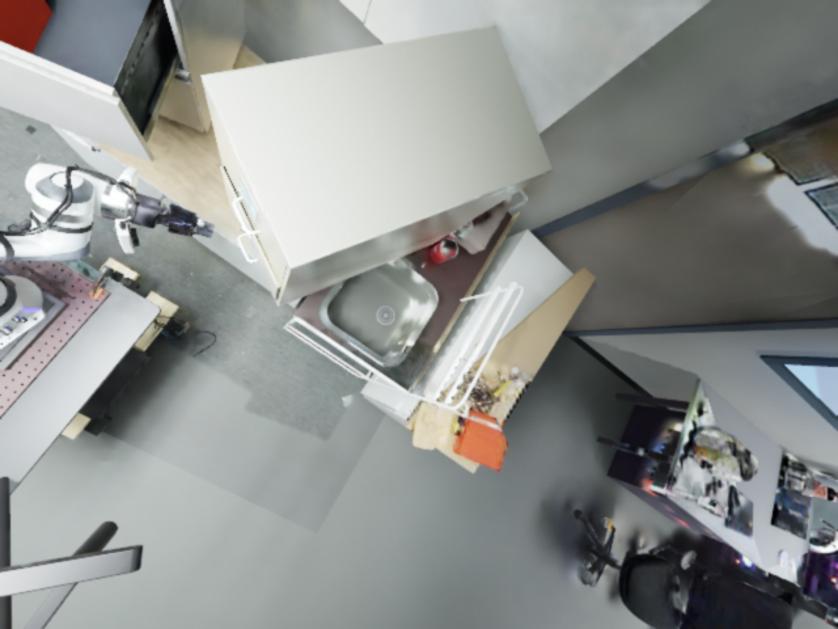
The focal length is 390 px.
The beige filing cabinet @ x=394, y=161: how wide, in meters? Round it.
0.8 m
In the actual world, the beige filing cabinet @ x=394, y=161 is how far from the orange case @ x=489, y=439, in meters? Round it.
1.3 m
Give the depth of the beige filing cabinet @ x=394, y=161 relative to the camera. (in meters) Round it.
0.8 m
